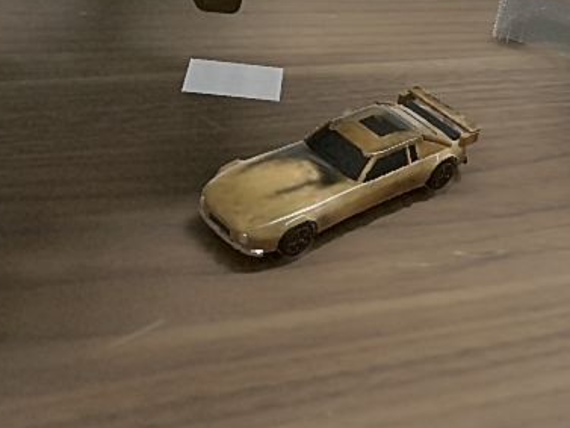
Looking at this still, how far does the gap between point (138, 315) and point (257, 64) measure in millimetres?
115

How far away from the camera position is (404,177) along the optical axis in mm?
249

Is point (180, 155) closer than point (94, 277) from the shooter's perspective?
No

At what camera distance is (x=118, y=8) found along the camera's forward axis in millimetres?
329

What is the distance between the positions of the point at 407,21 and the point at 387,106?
3.42 inches

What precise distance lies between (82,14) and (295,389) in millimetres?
170

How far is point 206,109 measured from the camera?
11.23 inches

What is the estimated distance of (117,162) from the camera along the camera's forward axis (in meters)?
0.26

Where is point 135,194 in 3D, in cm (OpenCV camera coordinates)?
(-3.8, -0.5, 25.2)

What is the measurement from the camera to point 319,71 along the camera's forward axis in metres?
0.31

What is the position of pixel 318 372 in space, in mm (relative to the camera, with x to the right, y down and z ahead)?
(7, 34, 208)

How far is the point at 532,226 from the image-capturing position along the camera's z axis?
25.3 cm

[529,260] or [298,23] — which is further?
[298,23]

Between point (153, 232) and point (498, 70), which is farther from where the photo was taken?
point (498, 70)

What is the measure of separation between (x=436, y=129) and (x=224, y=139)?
5.9 cm

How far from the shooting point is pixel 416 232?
248 mm

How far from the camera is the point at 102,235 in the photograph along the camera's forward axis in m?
0.24
